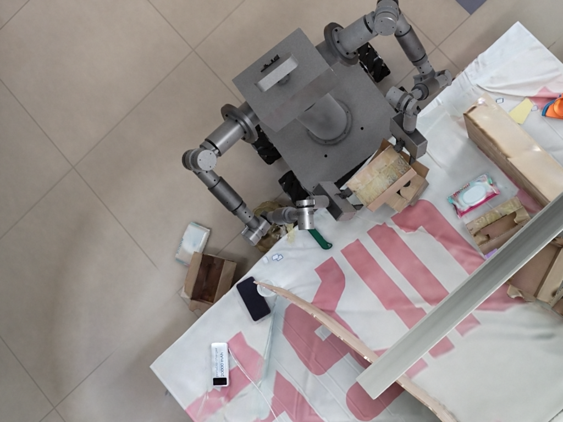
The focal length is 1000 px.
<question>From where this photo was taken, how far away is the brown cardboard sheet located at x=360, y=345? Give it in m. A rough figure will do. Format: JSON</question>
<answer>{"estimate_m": 3.6}</answer>
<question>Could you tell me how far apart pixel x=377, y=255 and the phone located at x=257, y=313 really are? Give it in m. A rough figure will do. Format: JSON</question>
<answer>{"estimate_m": 0.5}</answer>
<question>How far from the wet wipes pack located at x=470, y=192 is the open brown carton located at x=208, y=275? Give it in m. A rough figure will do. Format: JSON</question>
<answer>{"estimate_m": 1.4}</answer>
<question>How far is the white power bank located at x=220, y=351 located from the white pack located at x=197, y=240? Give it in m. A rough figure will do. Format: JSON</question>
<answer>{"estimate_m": 0.7}</answer>
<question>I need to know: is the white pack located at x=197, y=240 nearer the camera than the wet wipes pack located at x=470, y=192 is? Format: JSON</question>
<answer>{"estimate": false}</answer>
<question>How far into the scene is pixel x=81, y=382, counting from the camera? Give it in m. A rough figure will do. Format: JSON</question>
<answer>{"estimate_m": 4.6}</answer>
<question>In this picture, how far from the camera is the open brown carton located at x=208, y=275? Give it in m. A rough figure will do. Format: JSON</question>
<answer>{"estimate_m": 4.5}</answer>
